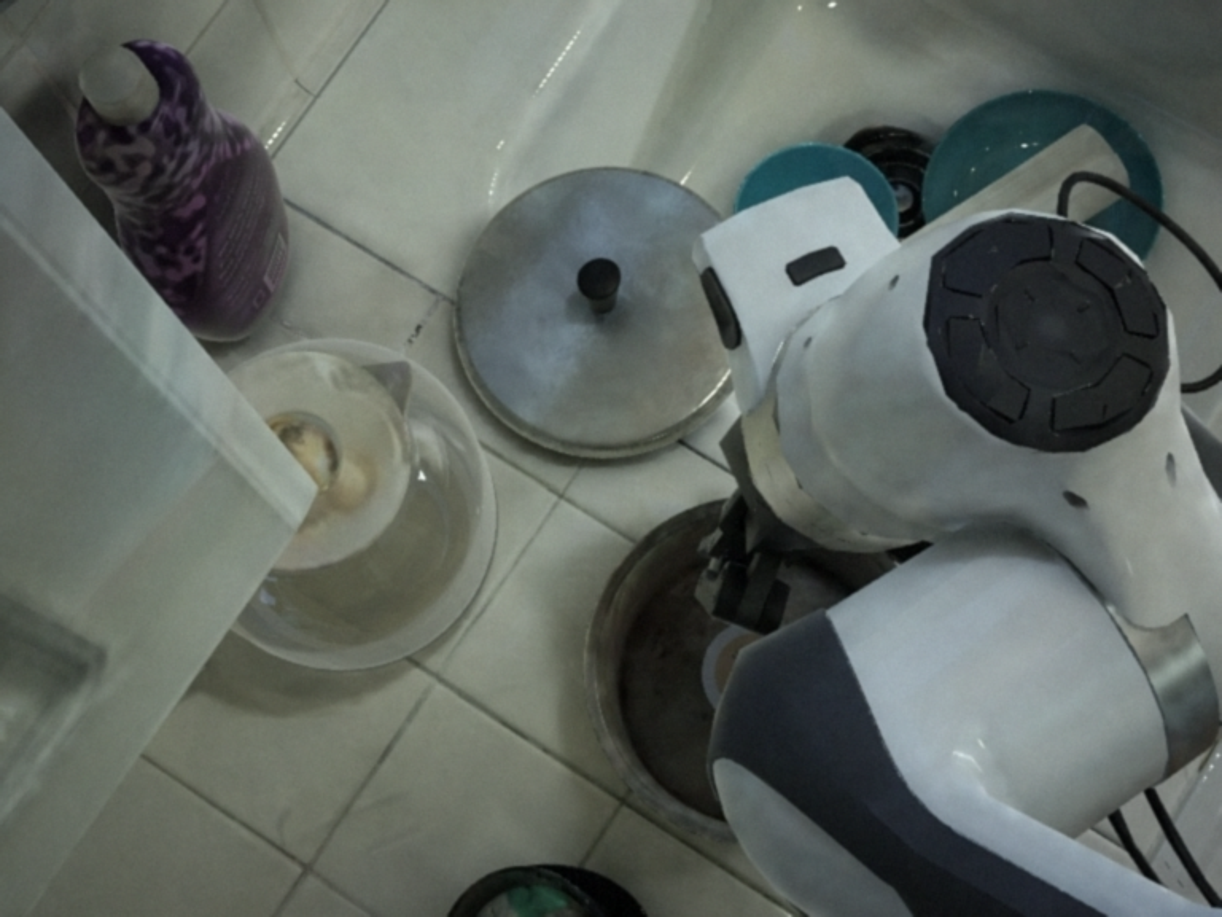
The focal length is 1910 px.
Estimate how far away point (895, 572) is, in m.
0.576
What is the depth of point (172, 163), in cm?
83.3
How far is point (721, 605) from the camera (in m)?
0.750
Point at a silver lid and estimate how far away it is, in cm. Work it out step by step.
Pixel: (540, 282)
Edges: (584, 168), (598, 456)
Size in the image = sqrt((598 - 584)^2 + (456 - 168)^2) = 288 px
Real size ≈ 15.5 cm
Distance = focal length * real size / size in the image = 1910 * 15.5 / 288 = 102.8 cm
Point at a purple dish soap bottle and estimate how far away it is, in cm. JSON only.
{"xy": [159, 158], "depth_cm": 82.3}
